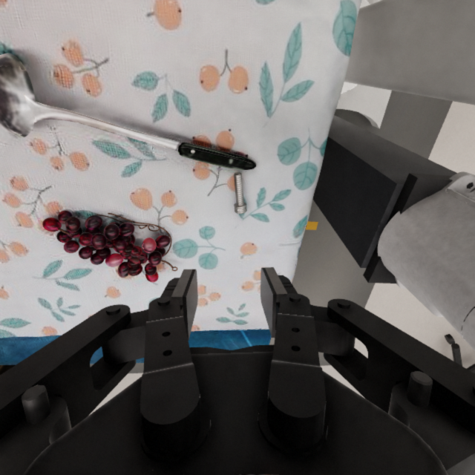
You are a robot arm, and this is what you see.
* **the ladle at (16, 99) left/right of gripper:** left
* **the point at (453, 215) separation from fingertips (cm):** 30.3
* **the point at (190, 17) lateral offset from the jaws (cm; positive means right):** -3.2
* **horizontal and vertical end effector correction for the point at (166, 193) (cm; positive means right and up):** (-7.4, +3.5)
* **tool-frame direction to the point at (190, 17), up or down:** up
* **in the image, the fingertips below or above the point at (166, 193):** below
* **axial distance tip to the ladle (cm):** 12.2
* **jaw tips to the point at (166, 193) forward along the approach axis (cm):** 19.9
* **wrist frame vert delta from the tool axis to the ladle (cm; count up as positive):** +12.2
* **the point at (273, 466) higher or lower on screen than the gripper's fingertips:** lower
